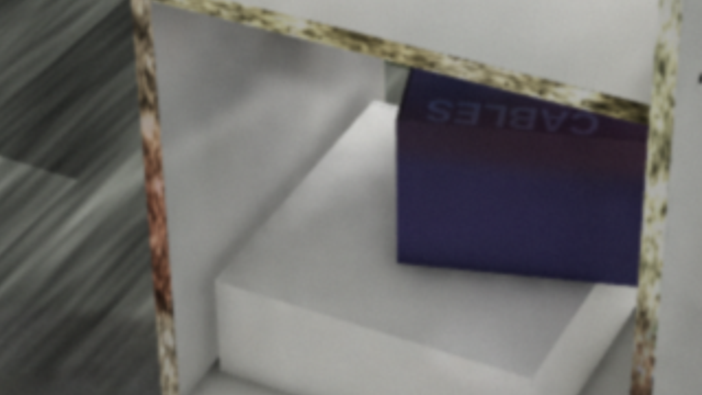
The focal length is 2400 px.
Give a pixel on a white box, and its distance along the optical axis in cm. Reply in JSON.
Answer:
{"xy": [448, 343], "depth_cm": 139.7}

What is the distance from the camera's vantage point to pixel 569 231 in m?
1.42

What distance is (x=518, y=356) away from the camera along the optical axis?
1387mm

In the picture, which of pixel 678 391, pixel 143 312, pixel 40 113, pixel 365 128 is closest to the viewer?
pixel 678 391

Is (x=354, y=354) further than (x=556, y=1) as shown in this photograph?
Yes

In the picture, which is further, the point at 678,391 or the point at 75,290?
the point at 75,290

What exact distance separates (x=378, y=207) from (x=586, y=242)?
0.15 meters

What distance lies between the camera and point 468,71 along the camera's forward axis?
1.23 m

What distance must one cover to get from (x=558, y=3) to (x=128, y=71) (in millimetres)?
2010

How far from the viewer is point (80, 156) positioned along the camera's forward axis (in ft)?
10.08

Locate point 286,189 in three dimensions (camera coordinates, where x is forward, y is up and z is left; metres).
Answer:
(1.534, 0.005, 0.041)

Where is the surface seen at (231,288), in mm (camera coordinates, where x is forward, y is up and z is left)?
(1446, -55, 72)

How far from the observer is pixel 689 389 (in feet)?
4.51

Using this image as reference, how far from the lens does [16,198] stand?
9.840 feet

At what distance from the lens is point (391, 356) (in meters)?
1.41

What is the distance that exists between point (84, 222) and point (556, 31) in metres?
1.77

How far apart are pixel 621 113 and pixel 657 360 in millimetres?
157

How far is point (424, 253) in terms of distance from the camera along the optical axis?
1450 mm
